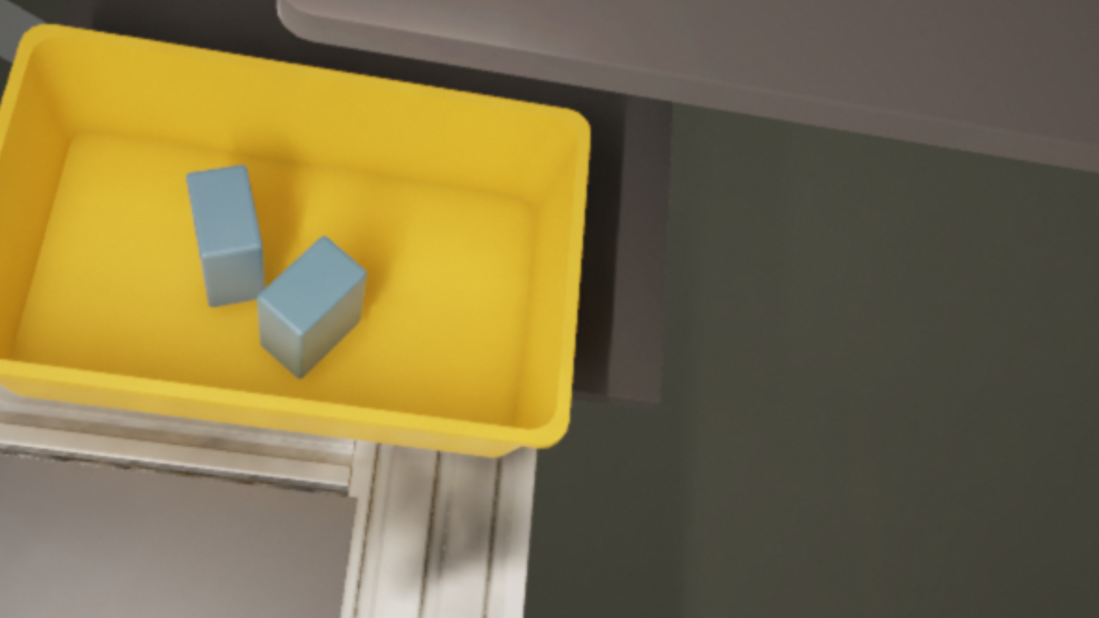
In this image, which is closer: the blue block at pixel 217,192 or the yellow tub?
The blue block.

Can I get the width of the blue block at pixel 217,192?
Around 2.7 cm.

